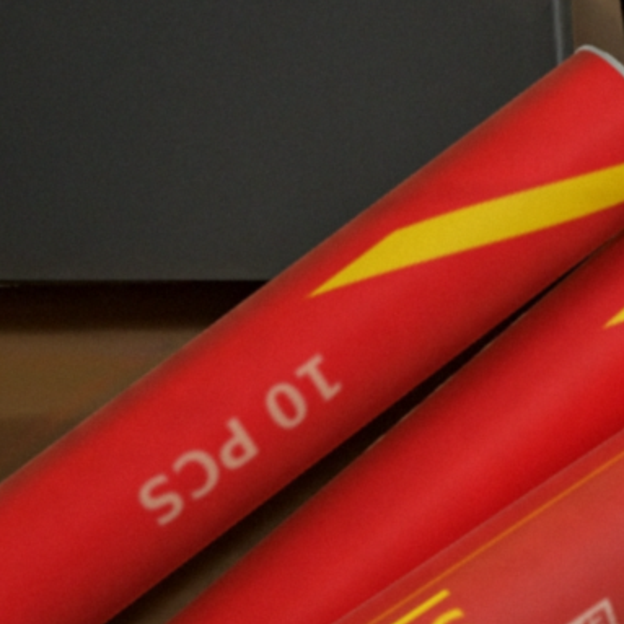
From where the picture was taken, the surface at x=308, y=5 is about 1.33 metres away.
The estimated depth of the surface at x=457, y=528 from the camera is 1.22 metres.
The surface at x=41, y=605 lies at roughly 1.20 metres from the camera.
The surface at x=561, y=287 appears at a camera distance of 1.27 metres.
The surface at x=386, y=572 sits 1.21 metres from the camera.
From the viewpoint of this photo, the surface at x=193, y=507 is 1.21 metres away.
